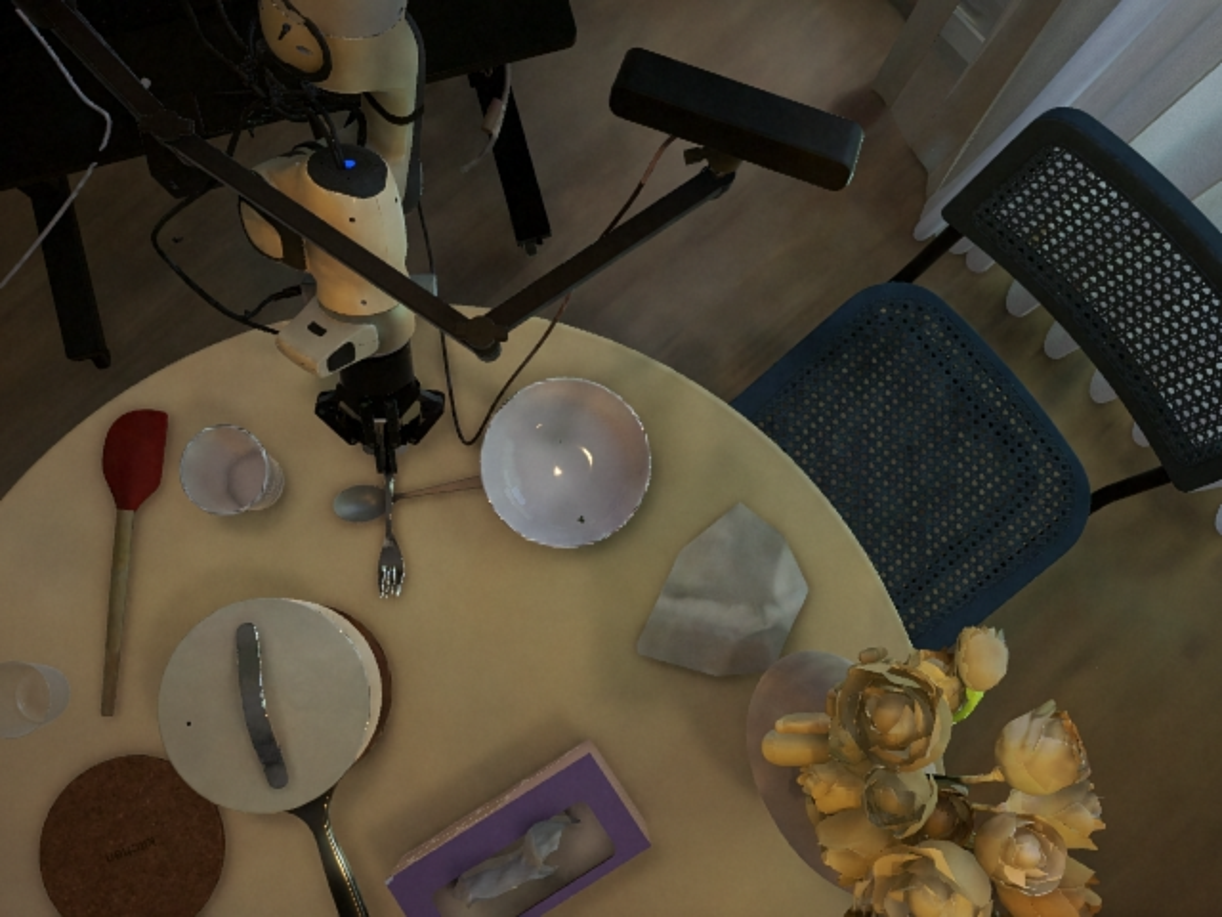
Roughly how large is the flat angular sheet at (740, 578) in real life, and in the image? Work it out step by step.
Real size ≈ 17.2 cm
Edge pixels: (698, 670), (766, 523)
Size in the image = √((766 − 698)² + (670 − 523)²) = 162 px
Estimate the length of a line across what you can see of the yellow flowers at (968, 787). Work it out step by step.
Real size ≈ 17.1 cm
Edge pixels: (823, 861), (1078, 732)
Size in the image = √((1078 − 823)² + (861 − 732)²) = 286 px
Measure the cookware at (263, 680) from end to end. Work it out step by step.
Real size ≈ 20.1 cm
Edge pixels: (263, 598), (263, 813)
Size in the image = 813 − 598 = 215 px
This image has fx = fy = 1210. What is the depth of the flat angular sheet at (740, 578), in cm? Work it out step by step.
Depth = focal length × real size ÷ size in the image = 1210 × 17.2 ÷ 162 = 128.5 cm
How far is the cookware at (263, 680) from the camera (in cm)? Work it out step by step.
Depth = focal length × real size ÷ size in the image = 1210 × 20.1 ÷ 215 = 113.1 cm
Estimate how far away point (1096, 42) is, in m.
1.397
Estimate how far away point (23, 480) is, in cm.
130.1
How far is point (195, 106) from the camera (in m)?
1.347
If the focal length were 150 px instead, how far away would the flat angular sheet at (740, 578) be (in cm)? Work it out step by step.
Depth = focal length × real size ÷ size in the image = 150 × 17.2 ÷ 162 = 15.9 cm
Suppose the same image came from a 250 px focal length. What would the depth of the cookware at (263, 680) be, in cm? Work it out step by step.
Depth = focal length × real size ÷ size in the image = 250 × 20.1 ÷ 215 = 23.4 cm
